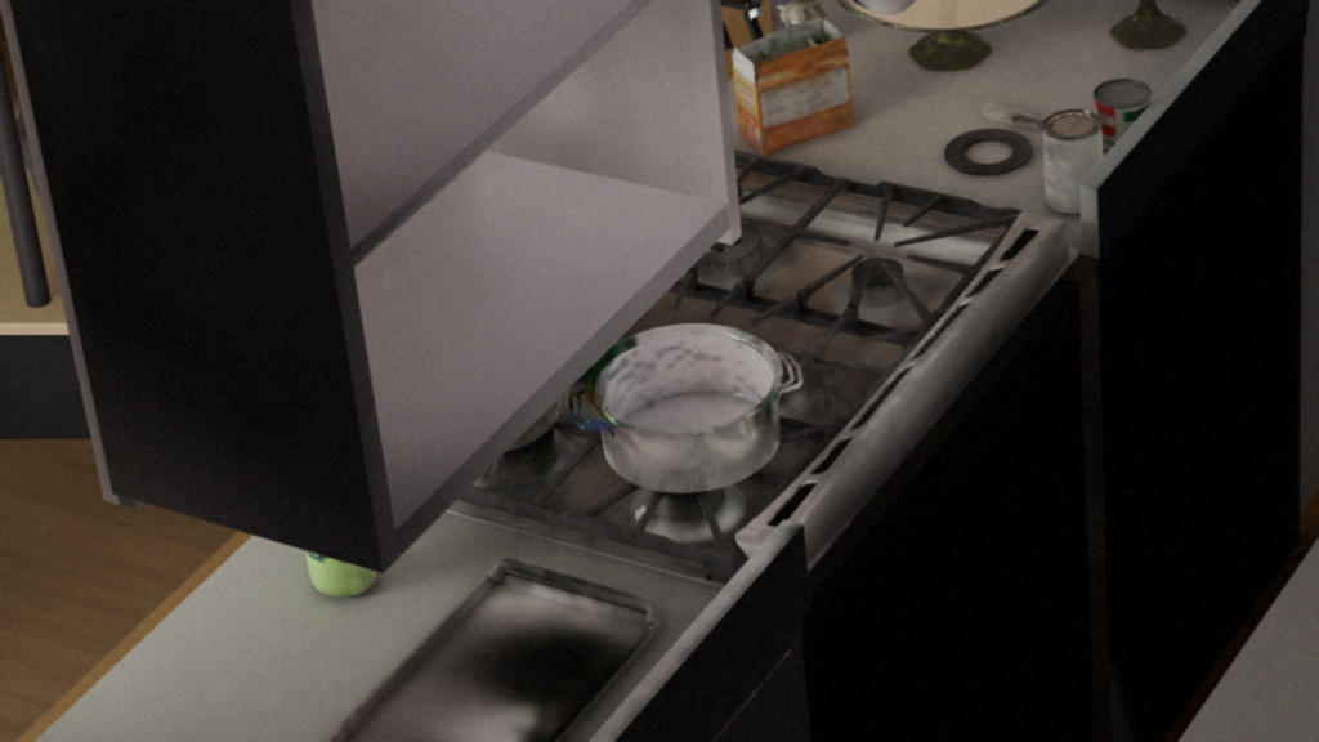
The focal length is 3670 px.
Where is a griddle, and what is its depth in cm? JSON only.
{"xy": [523, 639], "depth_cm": 398.5}
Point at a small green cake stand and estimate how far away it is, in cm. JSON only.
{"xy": [1130, 32], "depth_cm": 497.8}
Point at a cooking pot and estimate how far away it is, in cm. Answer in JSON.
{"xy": [710, 437], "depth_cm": 407.3}
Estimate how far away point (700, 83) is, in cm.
359.2
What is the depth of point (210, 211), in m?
3.102
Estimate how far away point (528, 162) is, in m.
3.753
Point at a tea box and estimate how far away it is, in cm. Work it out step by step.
Location: (782, 116)
Opposite edges: (736, 103), (850, 66)
Span in pixels = sqrt((850 - 736)^2 + (103 - 66)^2) = 120 px
True span: about 15.6 cm
Distance = focal length * true span / span in pixels = 3670 * 15.6 / 120 = 477.1 cm
